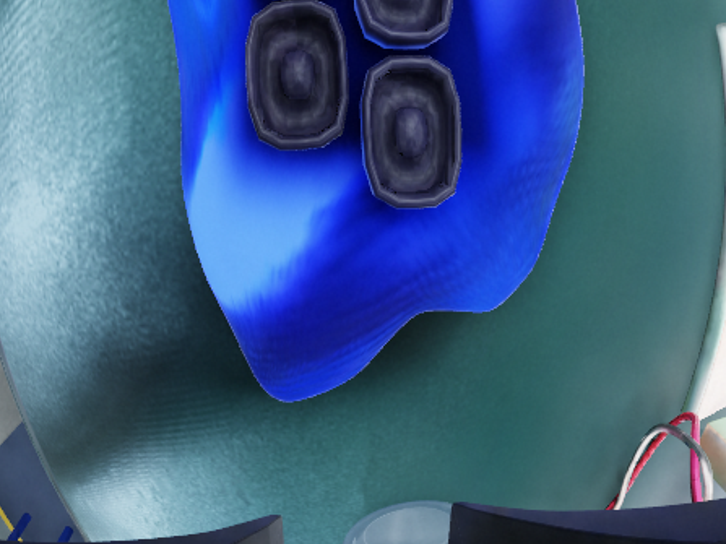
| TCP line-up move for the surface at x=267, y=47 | 3.1 cm left and 13.9 cm up. |
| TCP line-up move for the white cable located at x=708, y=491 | 15.2 cm right and 3.0 cm down. |
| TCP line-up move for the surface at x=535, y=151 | 6.5 cm right and 11.1 cm up. |
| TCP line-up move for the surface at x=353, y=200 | 0.3 cm left and 9.2 cm up. |
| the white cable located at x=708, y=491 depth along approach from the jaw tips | 2.9 cm. |
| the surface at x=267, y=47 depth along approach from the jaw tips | 2.3 cm. |
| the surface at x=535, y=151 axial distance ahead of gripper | 4.4 cm. |
